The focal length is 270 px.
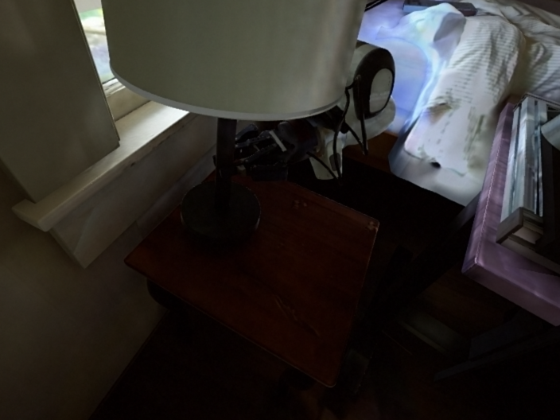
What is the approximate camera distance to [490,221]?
384 millimetres

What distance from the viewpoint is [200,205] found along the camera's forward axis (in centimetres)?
51.3

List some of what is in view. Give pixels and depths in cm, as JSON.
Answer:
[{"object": "white table lamp", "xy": [253, 29], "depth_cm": 20.1}]

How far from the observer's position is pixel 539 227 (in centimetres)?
33.1

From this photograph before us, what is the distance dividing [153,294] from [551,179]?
2.296 feet

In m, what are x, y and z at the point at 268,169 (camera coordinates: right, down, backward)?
(-0.020, -0.066, -0.432)

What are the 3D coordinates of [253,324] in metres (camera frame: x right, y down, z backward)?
(-0.046, 0.187, -0.459)

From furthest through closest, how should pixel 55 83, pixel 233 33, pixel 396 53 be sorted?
pixel 396 53, pixel 55 83, pixel 233 33

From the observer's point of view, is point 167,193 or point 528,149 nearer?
point 528,149

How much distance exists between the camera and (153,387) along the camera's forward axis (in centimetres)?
79.1

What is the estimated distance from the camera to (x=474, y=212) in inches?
22.65

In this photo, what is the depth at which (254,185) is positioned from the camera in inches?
26.13

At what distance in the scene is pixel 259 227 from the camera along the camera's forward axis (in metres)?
0.59

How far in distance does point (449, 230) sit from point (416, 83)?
40.3cm

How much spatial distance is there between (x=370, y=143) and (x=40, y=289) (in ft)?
2.91

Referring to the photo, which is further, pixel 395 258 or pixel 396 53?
pixel 395 258

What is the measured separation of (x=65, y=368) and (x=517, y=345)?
2.502 feet

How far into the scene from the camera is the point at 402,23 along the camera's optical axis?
751 mm
